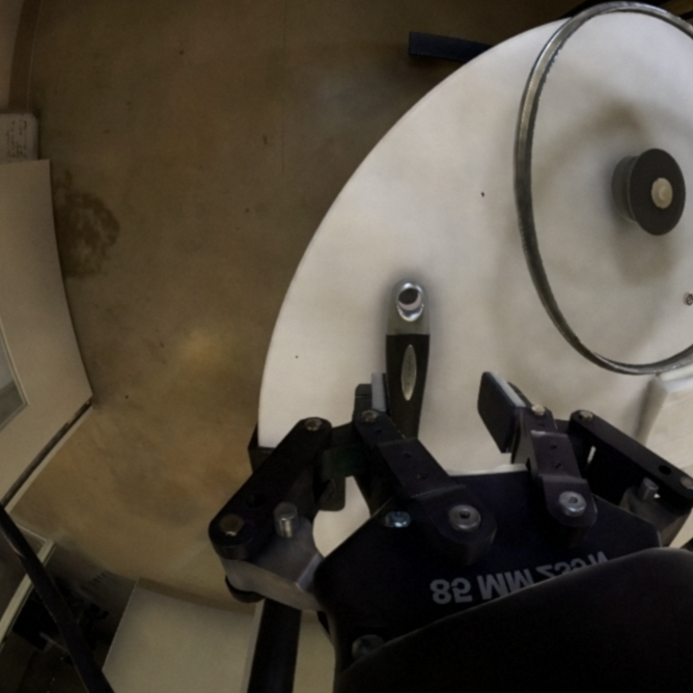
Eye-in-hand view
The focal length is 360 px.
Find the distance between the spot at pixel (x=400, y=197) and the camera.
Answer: Roughly 20.5 centimeters.
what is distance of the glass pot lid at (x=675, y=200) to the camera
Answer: Roughly 15.5 centimeters.
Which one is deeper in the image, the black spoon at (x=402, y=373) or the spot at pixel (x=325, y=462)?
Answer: The black spoon at (x=402, y=373).
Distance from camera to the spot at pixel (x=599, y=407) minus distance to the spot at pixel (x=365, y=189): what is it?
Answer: Roughly 6.7 centimeters.
